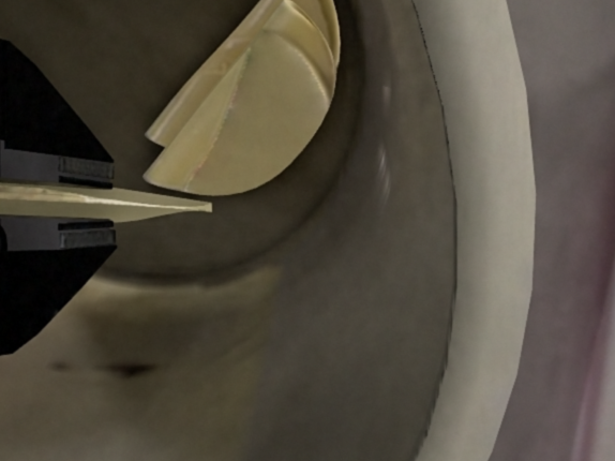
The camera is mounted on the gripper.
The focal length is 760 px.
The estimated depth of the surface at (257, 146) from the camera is twenty-nine centimetres.
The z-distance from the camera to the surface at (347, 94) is twenty-nine centimetres.
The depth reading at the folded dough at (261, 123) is twenty-eight centimetres.
